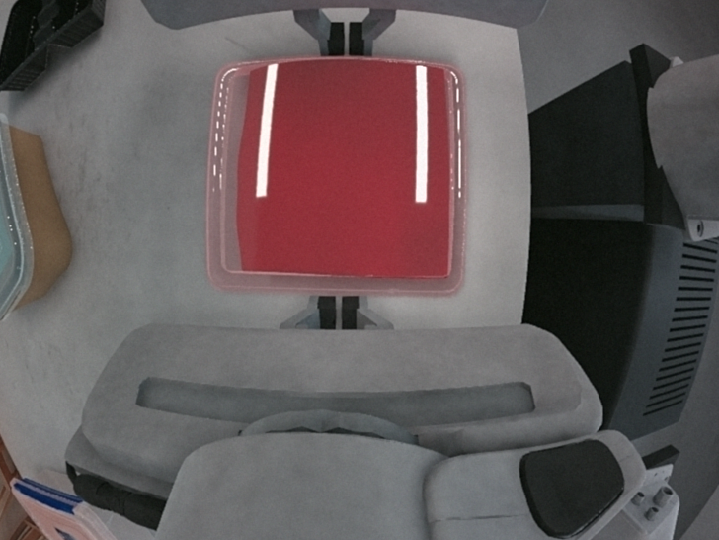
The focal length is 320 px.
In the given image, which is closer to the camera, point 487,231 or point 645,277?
point 487,231

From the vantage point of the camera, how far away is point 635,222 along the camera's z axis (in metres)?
0.33

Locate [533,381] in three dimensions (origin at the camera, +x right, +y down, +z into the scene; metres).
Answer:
(0.065, 0.041, 0.102)

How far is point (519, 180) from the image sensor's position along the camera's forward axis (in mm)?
198

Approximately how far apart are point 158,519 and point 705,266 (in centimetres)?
67.3

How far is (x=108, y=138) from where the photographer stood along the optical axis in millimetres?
185

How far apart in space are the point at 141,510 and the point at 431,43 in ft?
0.93

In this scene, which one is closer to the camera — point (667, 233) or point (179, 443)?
point (179, 443)

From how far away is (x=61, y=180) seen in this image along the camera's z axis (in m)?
0.19

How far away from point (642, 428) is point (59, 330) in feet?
2.62

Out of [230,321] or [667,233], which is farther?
[667,233]

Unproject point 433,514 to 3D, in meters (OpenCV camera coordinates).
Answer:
(0.013, 0.042, 0.044)

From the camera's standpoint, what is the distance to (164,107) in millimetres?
184

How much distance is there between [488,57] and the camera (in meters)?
0.18

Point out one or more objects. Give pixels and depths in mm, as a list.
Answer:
- red rectangular slab (280, 184): 170 mm
- black plastic container (94, 11): 143 mm

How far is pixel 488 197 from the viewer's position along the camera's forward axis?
0.654 feet

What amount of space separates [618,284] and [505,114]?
344 millimetres

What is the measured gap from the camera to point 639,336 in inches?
12.48
